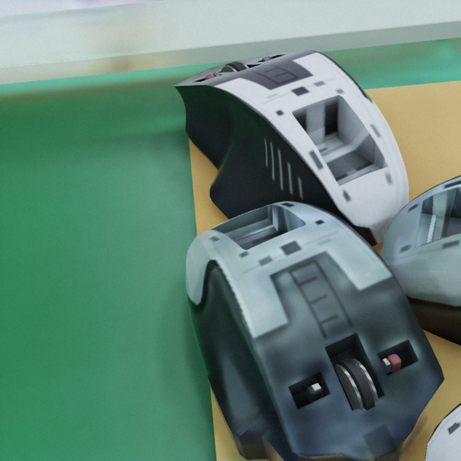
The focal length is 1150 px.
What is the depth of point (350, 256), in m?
0.369
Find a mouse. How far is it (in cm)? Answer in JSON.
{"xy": [262, 311], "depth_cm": 35.9}
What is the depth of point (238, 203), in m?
0.446
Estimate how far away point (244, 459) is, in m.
0.370
